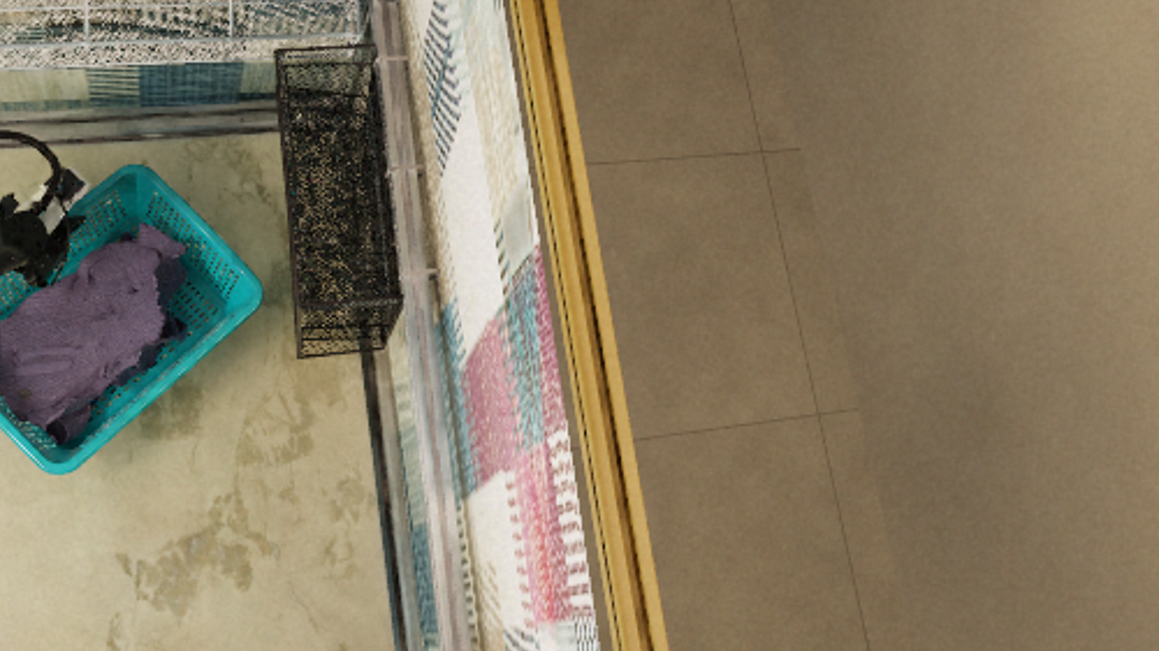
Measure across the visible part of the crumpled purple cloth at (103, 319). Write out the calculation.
Physical size ≈ 29.2 cm
Opposite edges: (8, 405), (187, 245)
Size in pixels = √((187 − 8)² + (405 − 245)²) = 240 px
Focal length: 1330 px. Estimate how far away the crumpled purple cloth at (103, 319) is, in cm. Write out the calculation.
Depth = focal length × physical size / size in pixels = 1330 × 29.2 / 240 = 161.8 cm
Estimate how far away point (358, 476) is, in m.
1.817
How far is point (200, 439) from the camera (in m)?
1.778
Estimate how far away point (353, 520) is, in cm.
179.6
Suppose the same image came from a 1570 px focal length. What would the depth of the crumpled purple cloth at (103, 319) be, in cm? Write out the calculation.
Depth = focal length × physical size / size in pixels = 1570 × 29.2 / 240 = 191.0 cm
